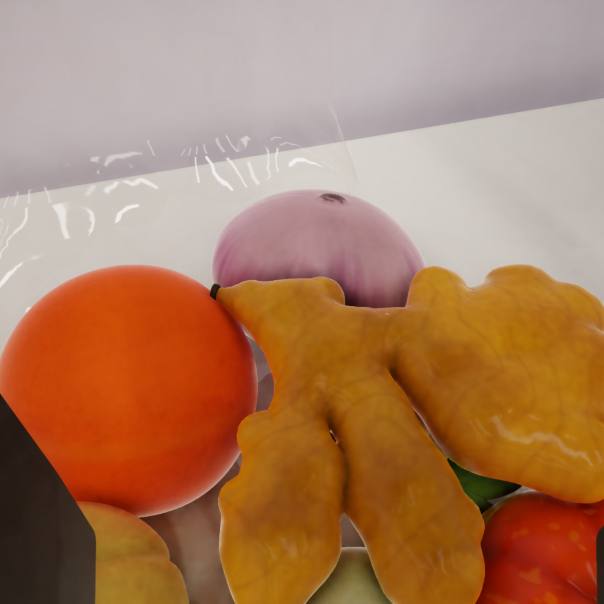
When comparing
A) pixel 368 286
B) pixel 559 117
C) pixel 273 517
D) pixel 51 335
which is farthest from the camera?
pixel 559 117

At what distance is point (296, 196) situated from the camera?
0.662 ft

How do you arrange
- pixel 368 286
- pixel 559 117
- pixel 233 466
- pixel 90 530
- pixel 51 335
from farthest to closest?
pixel 559 117, pixel 233 466, pixel 368 286, pixel 51 335, pixel 90 530

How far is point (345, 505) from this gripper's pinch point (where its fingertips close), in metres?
0.049

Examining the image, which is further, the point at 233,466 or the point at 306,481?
the point at 233,466

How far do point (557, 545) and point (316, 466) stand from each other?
61 millimetres

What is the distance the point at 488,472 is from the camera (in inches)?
5.54

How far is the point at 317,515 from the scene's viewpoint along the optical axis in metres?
0.122

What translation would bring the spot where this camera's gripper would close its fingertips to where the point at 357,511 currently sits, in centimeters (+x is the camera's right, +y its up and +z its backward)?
(0.6, -0.8, -4.5)

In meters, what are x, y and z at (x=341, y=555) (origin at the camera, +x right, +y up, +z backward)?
(0.010, -0.062, -0.139)

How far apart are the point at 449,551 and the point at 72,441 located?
3.63 inches

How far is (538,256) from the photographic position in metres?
0.269

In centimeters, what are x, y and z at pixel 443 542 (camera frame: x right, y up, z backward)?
(3.0, -5.0, -11.9)

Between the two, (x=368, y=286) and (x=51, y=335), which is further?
(x=368, y=286)

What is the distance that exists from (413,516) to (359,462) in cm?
1.7

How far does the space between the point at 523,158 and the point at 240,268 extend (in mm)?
210

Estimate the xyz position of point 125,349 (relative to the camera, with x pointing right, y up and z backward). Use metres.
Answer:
(-0.044, -0.012, -0.142)

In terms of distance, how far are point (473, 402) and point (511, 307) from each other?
3.4cm

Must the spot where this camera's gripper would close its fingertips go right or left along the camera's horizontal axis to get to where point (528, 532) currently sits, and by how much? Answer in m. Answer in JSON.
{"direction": "right", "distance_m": 0.049}

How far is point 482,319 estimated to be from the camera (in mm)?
156

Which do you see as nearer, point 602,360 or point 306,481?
point 306,481

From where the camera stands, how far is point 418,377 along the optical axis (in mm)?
150

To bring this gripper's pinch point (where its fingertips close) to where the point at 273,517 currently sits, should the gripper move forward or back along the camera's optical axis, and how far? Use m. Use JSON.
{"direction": "forward", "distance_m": 0.036}

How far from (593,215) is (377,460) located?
220 mm

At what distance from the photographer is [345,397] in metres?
0.142

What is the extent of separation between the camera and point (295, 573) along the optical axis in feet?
0.382

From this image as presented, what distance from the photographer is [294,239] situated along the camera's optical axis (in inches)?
7.24
